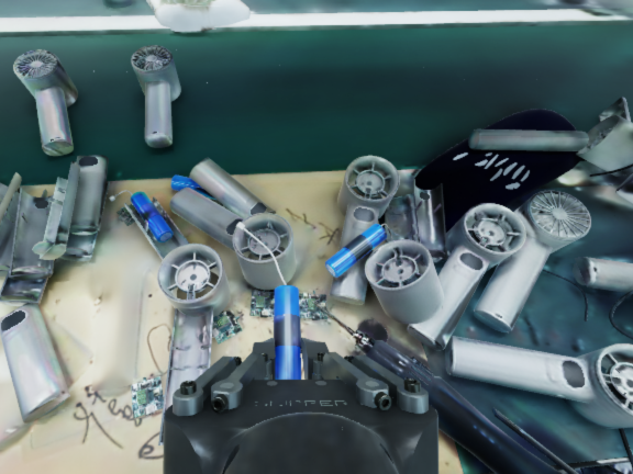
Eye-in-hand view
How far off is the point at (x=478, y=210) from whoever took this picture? ~341 mm
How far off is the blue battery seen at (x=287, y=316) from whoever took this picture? ~215 mm
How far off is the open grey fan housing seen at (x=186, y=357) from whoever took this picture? ~258 mm
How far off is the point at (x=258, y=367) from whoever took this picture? ~140 mm
